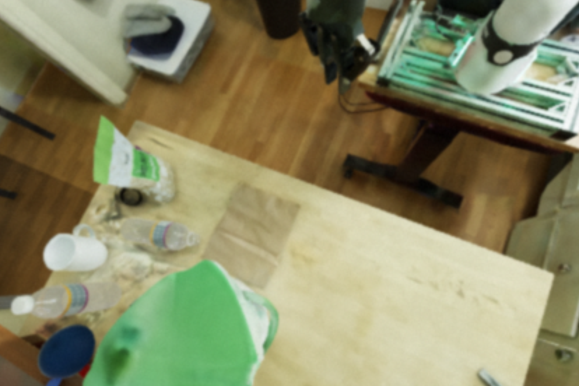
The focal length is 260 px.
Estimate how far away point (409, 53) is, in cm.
75.4
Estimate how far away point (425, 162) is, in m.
1.076
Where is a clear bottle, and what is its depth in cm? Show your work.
Location: (146, 230)
Edges: (121, 227), (199, 240)
Size in the image = √((199 − 121)² + (240 − 227)²) = 79 px
Physical size ≈ 18.2 cm
Distance from the camera = focal length × physical size / size in the image = 260 × 18.2 / 79 = 59.9 cm
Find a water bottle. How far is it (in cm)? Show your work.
Location: (70, 299)
Edges: (63, 284), (69, 316)
Size in the image = √((69 − 63)² + (316 − 284)²) = 33 px
Physical size ≈ 6.5 cm
Distance from the camera = focal length × physical size / size in the image = 260 × 6.5 / 33 = 51.2 cm
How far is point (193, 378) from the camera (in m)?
0.346
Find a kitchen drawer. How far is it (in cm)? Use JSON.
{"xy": [575, 238], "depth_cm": 94.3}
